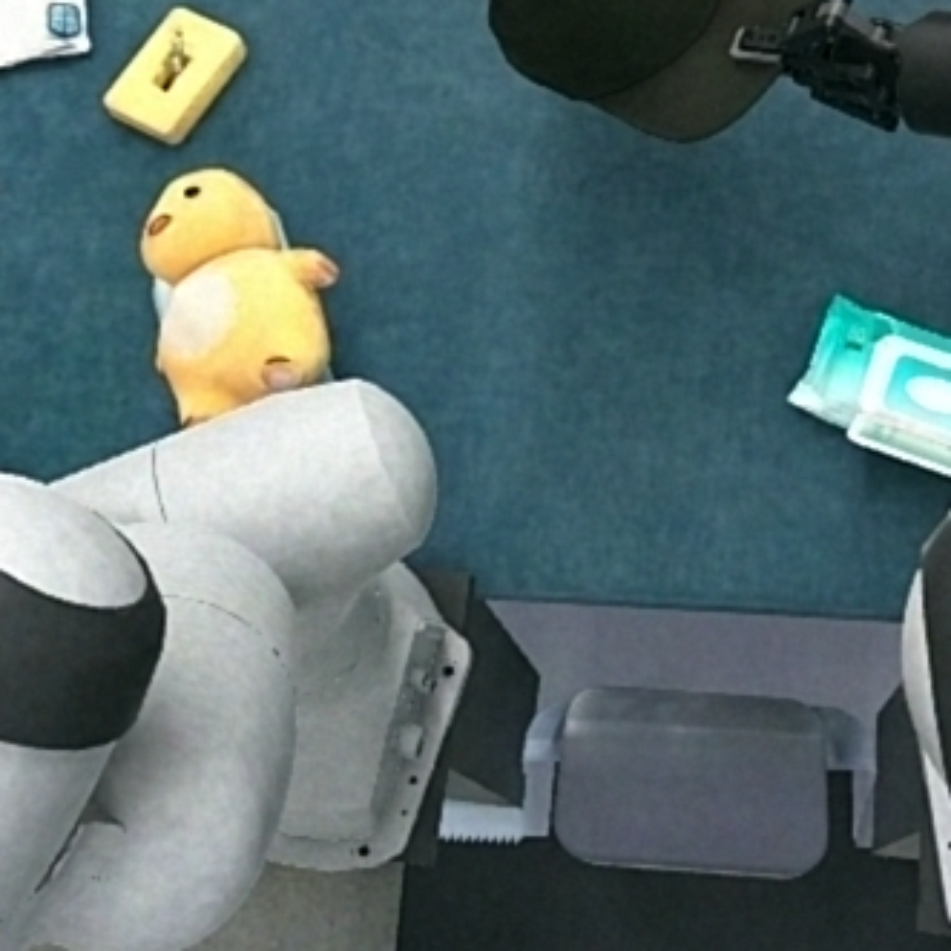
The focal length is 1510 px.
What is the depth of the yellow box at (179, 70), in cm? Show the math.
Actual size: about 11.3 cm
Endpoints: (137, 126), (216, 23)
Size in pixels = sqrt((216 - 137)^2 + (126 - 23)^2) = 130 px
Depth = focal length * actual size / size in pixels = 1510 * 11.3 / 130 = 131.3 cm
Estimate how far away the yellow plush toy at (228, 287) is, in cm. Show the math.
Actual size: about 11.9 cm
Endpoints: (166, 308), (324, 256)
Size in pixels = sqrt((324 - 166)^2 + (308 - 256)^2) = 166 px
Depth = focal length * actual size / size in pixels = 1510 * 11.9 / 166 = 108.2 cm
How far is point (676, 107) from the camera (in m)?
0.99
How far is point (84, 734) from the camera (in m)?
0.43
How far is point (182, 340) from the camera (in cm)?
107.1
